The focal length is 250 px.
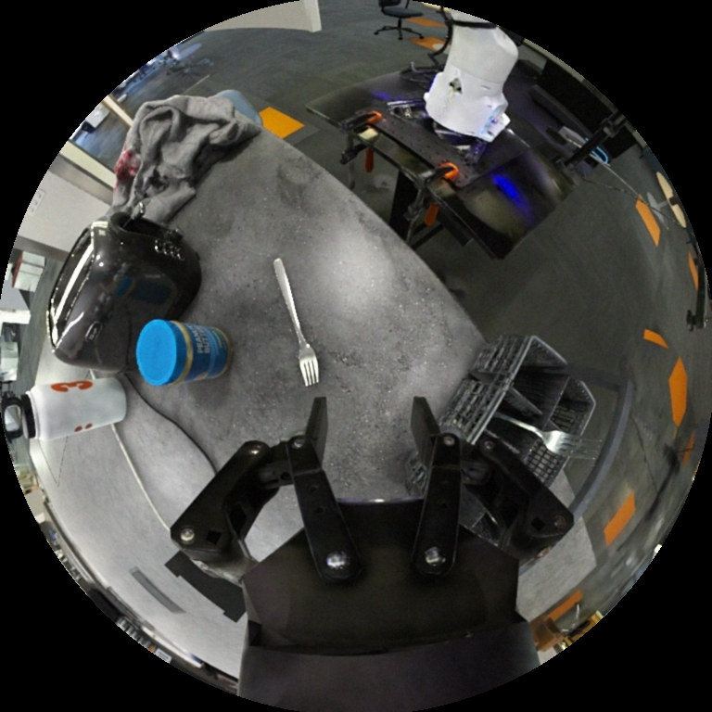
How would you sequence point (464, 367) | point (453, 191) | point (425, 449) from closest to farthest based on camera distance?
point (425, 449), point (464, 367), point (453, 191)

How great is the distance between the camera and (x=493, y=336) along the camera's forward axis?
1271 millimetres

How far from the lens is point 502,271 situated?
49.82 inches

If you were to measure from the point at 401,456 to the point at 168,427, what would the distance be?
39.4 centimetres

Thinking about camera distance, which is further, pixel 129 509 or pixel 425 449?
pixel 129 509

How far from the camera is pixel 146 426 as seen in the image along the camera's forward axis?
13.28 inches

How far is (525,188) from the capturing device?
1.206 ft

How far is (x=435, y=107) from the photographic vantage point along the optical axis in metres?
0.295

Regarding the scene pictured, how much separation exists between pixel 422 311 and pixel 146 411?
1.653 feet

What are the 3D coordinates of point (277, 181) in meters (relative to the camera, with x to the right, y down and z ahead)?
(-0.130, -0.291, 0.328)

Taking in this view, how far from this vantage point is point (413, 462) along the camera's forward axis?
1.002ft

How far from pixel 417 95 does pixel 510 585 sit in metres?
0.793

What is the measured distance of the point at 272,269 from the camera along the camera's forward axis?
329 mm

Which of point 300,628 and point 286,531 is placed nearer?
point 300,628

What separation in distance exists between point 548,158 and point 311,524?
0.830 metres

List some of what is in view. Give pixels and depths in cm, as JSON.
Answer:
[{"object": "grey sweatshirt", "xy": [171, 172], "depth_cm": 27.6}, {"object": "black toaster", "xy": [114, 309], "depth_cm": 20.0}, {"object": "peanut butter jar", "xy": [216, 355], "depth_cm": 28.6}, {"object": "silver fork", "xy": [305, 350], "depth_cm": 32.6}, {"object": "white water bottle", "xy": [105, 404], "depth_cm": 27.7}, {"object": "utensil holder", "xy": [539, 382], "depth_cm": 25.1}]

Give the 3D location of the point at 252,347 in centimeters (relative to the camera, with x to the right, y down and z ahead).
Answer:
(-14.6, -1.2, 33.1)

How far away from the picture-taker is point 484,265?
49.92 inches
